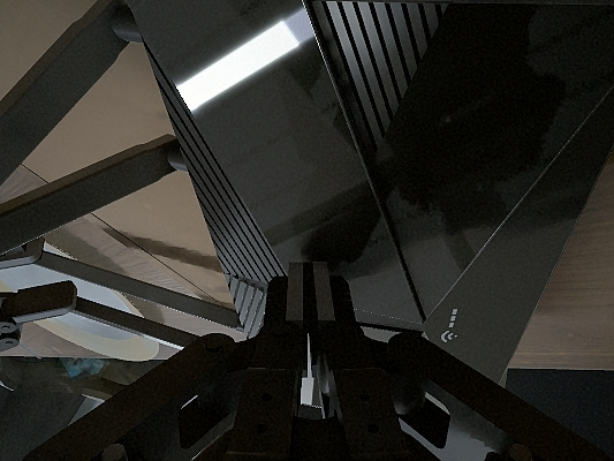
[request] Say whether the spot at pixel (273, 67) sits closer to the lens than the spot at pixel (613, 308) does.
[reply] yes
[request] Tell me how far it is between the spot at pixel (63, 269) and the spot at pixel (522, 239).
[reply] around 25.9 centimetres
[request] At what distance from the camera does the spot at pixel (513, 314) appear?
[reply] around 20.2 centimetres
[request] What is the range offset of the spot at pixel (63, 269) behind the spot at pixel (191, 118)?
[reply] around 14.9 centimetres
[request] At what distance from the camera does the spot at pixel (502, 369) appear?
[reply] around 23.9 centimetres
